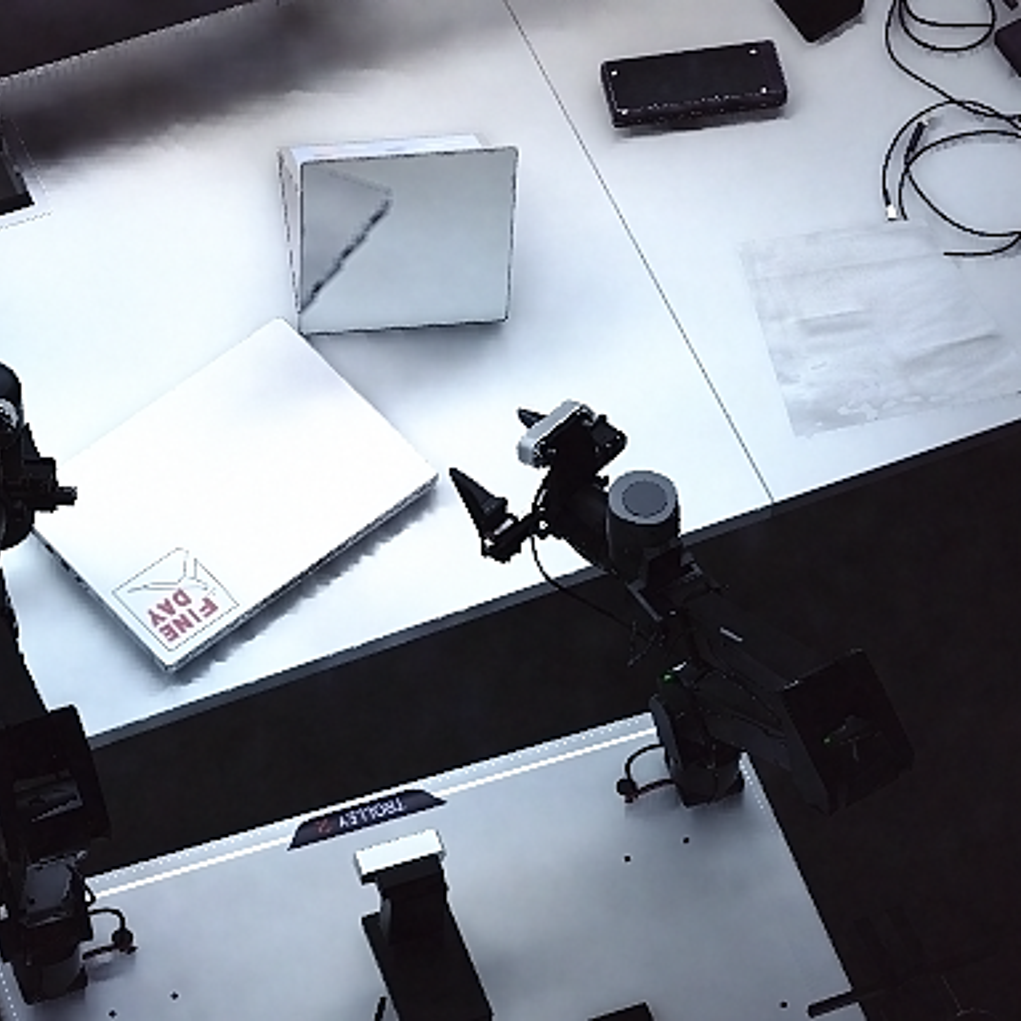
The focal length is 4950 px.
Q: From the image, estimate how long the black box really is. Measure in metres.
A: 0.18
